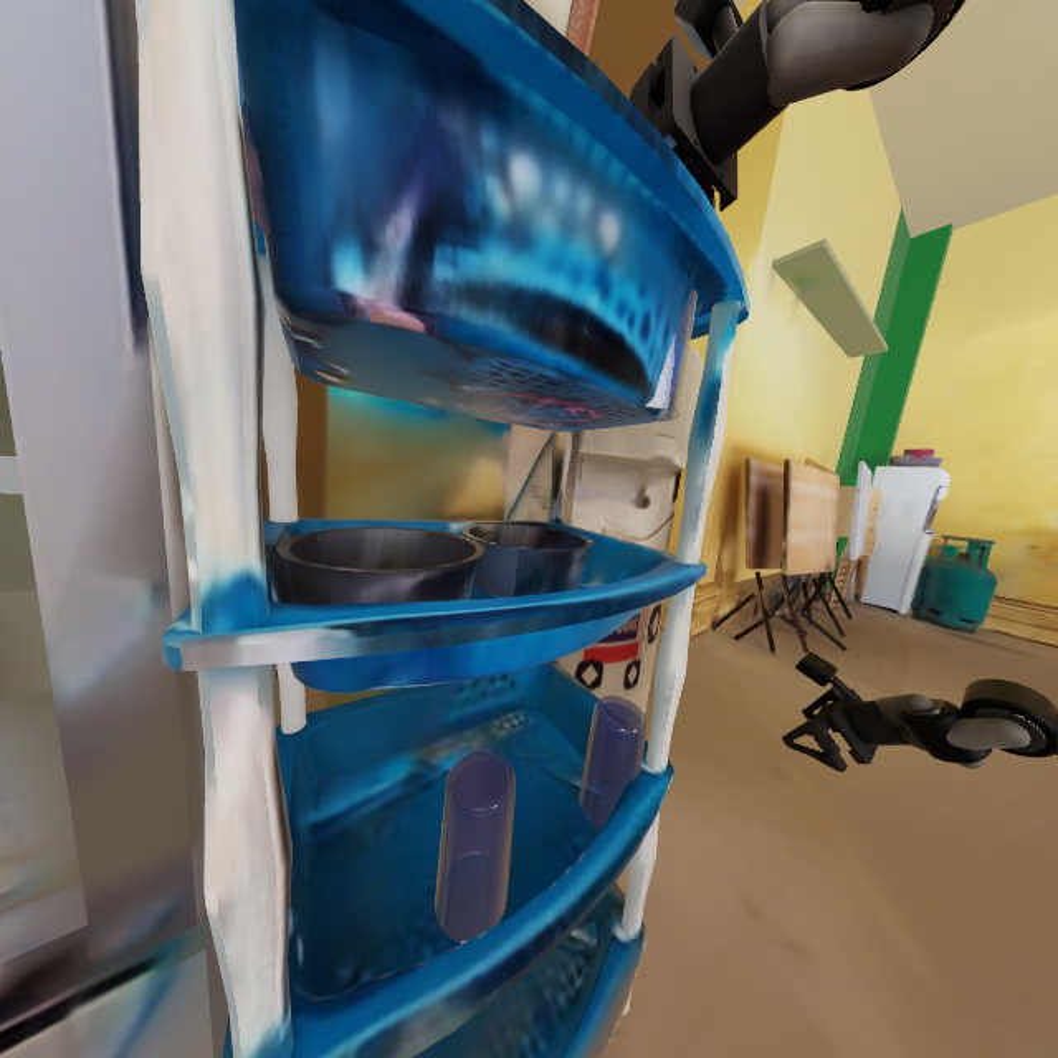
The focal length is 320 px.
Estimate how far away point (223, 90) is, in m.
0.108
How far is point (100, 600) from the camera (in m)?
0.216
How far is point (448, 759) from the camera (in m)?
0.449
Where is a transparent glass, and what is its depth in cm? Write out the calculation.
Location: (605, 764)
Edge pixels: (585, 758), (641, 767)
Size in pixels = sqrt((641 - 585)^2 + (767 - 758)^2) = 57 px
Real size: about 6.5 cm
Distance = focal length * real size / size in pixels = 320 * 6.5 / 57 = 36.5 cm
